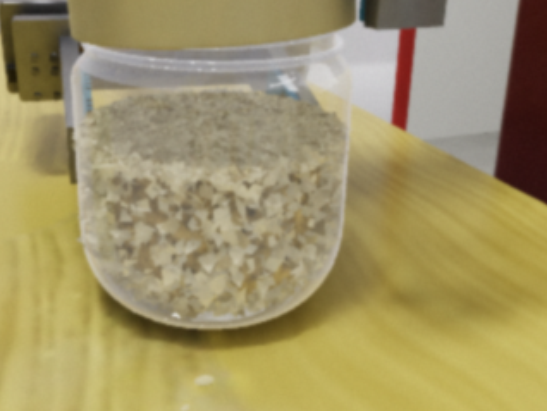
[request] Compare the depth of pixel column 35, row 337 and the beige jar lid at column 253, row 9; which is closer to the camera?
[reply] beige jar lid at column 253, row 9
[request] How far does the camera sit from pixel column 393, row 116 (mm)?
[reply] 862
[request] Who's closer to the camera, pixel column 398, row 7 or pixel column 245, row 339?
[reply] pixel column 398, row 7
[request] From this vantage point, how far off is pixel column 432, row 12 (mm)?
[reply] 180
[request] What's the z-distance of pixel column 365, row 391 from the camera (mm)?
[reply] 187
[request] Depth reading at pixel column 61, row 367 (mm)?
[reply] 191
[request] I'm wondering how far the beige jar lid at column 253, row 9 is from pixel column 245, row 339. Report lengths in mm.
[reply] 97
